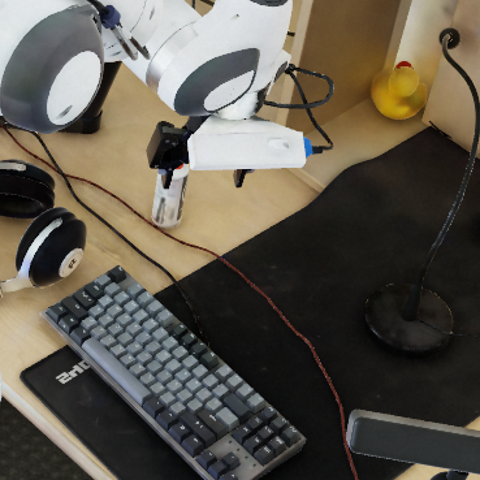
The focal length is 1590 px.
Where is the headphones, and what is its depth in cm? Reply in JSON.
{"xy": [60, 228], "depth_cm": 203.3}
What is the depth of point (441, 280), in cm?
216.6
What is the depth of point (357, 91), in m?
2.39
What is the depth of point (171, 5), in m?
1.70
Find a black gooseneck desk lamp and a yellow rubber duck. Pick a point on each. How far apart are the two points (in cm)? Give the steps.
Black gooseneck desk lamp: pixel (400, 338), depth: about 207.1 cm
Yellow rubber duck: pixel (398, 86), depth: about 235.5 cm
Difference in the image plane: about 35.7 cm
Depth difference = 235.5 - 207.1 = 28.4 cm
Straight-line distance = sqrt(difference in the image plane^2 + depth difference^2) = sqrt(35.7^2 + 28.4^2) = 45.6 cm
